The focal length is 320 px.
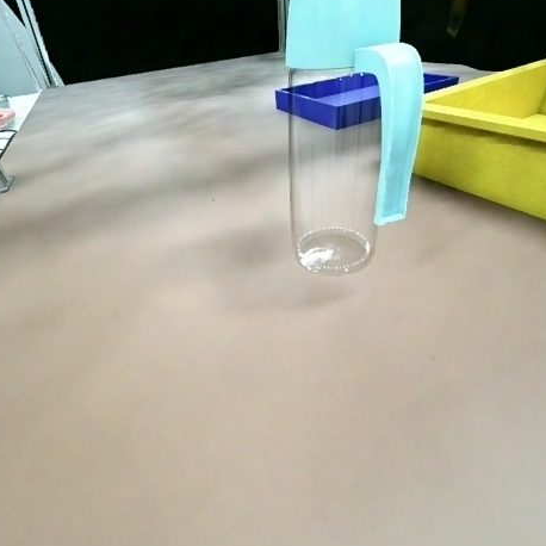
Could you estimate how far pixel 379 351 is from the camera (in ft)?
0.684

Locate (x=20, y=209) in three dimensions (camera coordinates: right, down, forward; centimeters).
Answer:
(-33.9, -8.6, 42.6)

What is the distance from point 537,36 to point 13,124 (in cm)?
136.0

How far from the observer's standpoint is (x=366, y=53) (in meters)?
0.158

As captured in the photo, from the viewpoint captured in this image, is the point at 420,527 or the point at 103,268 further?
the point at 103,268

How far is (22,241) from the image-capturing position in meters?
0.359

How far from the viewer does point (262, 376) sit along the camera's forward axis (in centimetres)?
20.2

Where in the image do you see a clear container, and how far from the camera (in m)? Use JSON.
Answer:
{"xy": [370, 160], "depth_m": 0.205}

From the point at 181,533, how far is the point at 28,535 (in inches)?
2.86

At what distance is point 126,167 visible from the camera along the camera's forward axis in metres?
0.514

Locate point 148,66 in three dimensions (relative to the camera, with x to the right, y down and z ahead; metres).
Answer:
(-0.575, -0.954, 1.451)

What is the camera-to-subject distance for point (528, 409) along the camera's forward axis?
0.172m

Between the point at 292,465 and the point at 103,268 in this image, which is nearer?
the point at 292,465

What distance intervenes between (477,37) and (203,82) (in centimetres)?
83.4

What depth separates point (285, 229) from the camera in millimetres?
330

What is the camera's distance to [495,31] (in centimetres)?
79.2

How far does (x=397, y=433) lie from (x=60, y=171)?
609 mm

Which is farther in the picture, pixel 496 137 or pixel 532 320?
pixel 496 137
